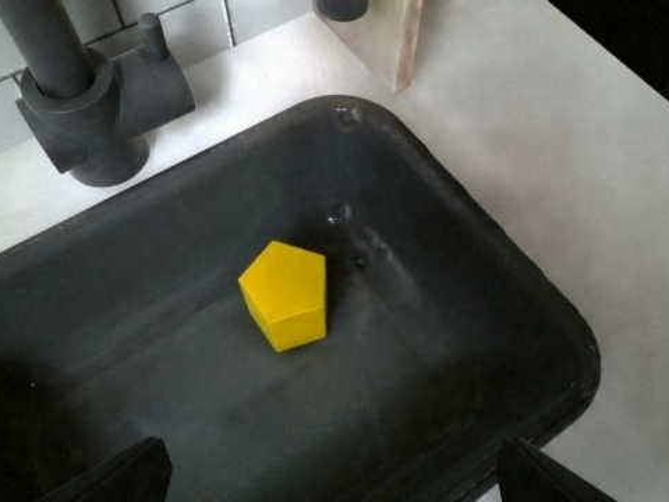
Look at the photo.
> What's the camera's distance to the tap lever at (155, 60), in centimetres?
23.6 centimetres.
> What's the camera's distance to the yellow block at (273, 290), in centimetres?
25.5 centimetres.
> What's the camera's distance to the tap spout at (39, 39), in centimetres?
19.5 centimetres.
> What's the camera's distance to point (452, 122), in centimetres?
27.4 centimetres.
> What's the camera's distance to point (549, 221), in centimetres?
24.9 centimetres.
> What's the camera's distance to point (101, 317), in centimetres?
27.8 centimetres.
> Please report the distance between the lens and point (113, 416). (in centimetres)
Close to 27.1 centimetres.
